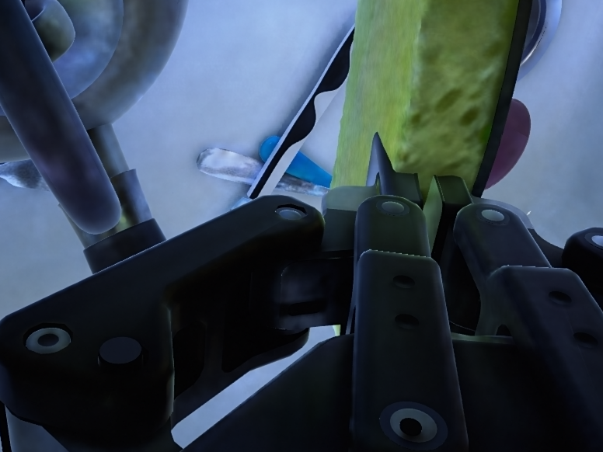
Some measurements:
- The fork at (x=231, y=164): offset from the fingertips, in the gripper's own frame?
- 3.1 inches to the left, 5.6 inches down, 12.0 inches forward
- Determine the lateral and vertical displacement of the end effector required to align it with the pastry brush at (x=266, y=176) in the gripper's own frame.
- 2.2 inches to the left, 6.0 inches down
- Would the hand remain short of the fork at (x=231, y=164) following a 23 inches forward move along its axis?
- no
